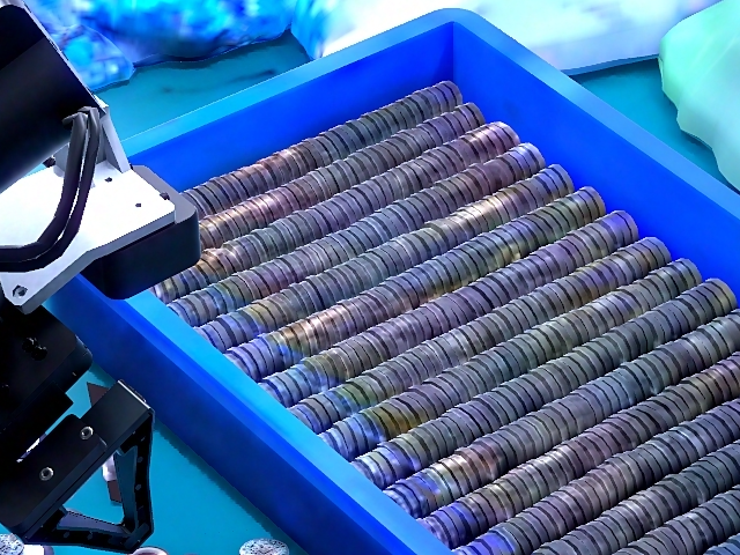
How far back from the lens is the spot at pixel column 441, row 165, in metres?
1.90
What's the z-distance of the spot at pixel column 668, row 238 from the camera, in metres?
1.88
What's the camera depth reading for the spot at pixel column 478, row 131, in metres?
1.92
What's the depth to the spot at pixel column 582, row 265, in metres?
1.84
depth from camera for the spot at pixel column 371, row 302
Measure in metres.
1.81
What is the distance between the spot at pixel column 478, row 131 and the spot at pixel column 371, row 302, measured point to point, in metres?
0.16
